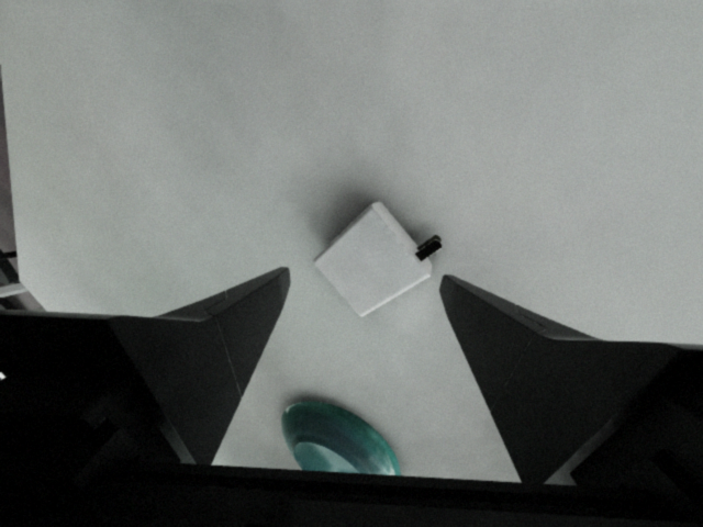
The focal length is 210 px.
Prompt: What's the distance to the white charger located at [386, 272] from the camera position? I need it in inches. Tell me briefly.
Response: 5.4 inches.

Prompt: What's the distance to point [581, 153] from the camera position? I need it in inches. Tell me briefly.
Response: 4.1 inches.

Prompt: What's the distance to point [92, 349] from the camera position? I need it in inches. Tell me briefly.
Response: 1.5 inches.

Prompt: What's the distance to point [599, 221] from the camera position? I need it in inches. Tell me briefly.
Response: 4.4 inches.

